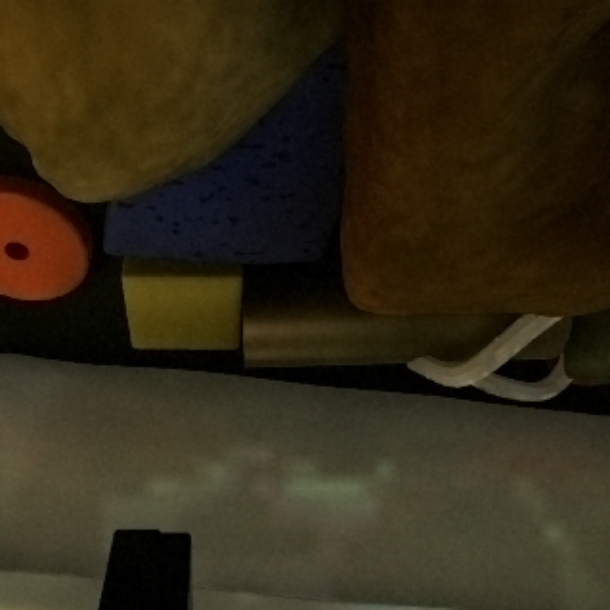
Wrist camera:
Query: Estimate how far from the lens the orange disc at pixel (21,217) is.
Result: 6.3 inches
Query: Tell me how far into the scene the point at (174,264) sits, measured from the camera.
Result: 6.8 inches
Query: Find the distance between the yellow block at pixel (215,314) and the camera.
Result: 7.1 inches
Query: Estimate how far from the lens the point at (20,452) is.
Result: 6.5 inches
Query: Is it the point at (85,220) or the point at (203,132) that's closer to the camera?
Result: the point at (203,132)
